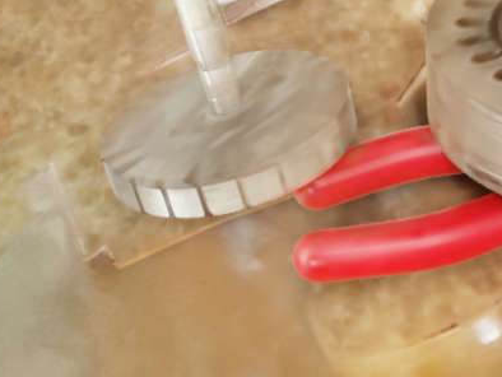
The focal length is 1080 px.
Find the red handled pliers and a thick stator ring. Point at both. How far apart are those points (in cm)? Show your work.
Red handled pliers: pixel (371, 251), depth ~ 38.4 cm
Thick stator ring: pixel (482, 42), depth ~ 39.0 cm
Offset across the image ~ 8.6 cm
Depth offset = 39.0 - 38.4 = 0.6 cm
Distance = sqrt(offset across the image**2 + depth offset**2) = sqrt(8.6**2 + 0.6**2) = 8.6 cm
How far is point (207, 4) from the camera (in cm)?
40.3
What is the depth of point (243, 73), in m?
0.46
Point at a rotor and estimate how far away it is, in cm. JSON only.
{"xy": [258, 124], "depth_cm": 41.3}
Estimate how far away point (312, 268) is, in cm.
38.6
